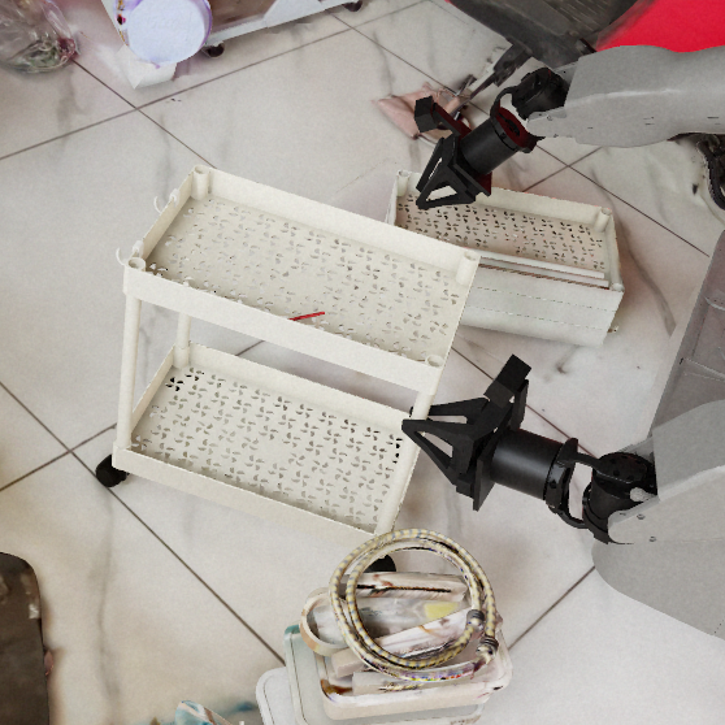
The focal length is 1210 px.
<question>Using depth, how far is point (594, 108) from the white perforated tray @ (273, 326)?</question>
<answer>approx. 0.52 m</answer>
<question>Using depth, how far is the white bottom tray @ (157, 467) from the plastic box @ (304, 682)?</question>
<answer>approx. 0.32 m</answer>
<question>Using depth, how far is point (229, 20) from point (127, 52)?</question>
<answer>approx. 0.22 m</answer>
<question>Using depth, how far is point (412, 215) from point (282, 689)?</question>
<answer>approx. 0.76 m</answer>
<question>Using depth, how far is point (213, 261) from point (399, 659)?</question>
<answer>approx. 0.43 m</answer>
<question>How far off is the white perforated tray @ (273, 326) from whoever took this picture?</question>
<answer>approx. 1.15 m</answer>
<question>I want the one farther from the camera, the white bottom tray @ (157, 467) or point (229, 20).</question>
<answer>point (229, 20)</answer>
